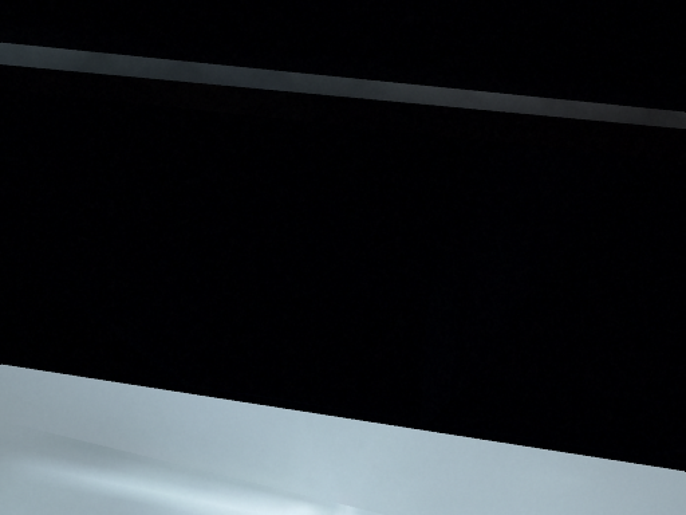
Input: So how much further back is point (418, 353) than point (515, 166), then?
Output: 0.479 m
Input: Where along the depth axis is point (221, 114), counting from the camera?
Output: 0.466 m
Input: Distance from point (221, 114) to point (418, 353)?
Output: 0.614 m
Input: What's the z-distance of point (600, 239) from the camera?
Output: 0.266 m
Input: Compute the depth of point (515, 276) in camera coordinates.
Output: 0.380 m
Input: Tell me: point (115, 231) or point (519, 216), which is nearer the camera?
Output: point (519, 216)
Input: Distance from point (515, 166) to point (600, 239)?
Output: 0.174 m
